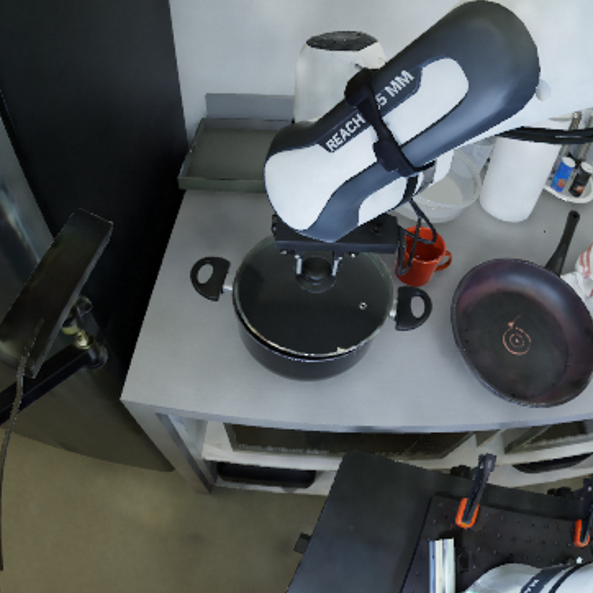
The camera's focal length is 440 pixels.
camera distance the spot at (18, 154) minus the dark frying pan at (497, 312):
-363 mm
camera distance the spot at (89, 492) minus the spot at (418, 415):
680 mm
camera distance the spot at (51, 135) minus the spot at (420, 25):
-383 mm
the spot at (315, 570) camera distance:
495 mm
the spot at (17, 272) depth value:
490 mm
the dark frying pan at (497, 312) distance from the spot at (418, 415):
269 mm
